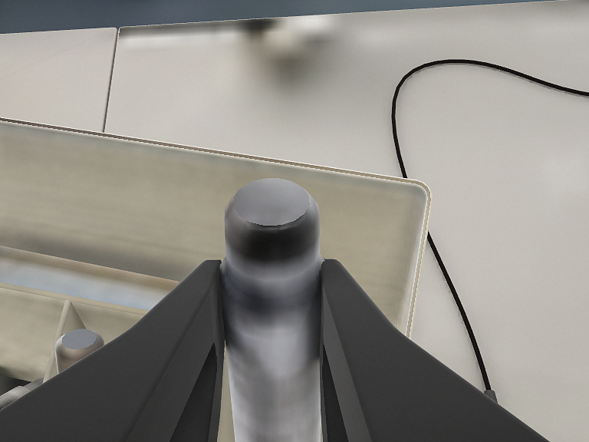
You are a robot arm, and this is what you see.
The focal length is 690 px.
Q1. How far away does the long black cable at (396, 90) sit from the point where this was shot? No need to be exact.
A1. Around 44cm.

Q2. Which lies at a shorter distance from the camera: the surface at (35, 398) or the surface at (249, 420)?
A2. The surface at (35, 398) is in front.

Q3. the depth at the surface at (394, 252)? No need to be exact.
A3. About 27cm.

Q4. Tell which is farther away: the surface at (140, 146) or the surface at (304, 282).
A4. The surface at (140, 146), it's more distant.

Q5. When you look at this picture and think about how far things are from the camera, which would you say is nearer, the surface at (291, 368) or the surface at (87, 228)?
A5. The surface at (291, 368) sits closer.

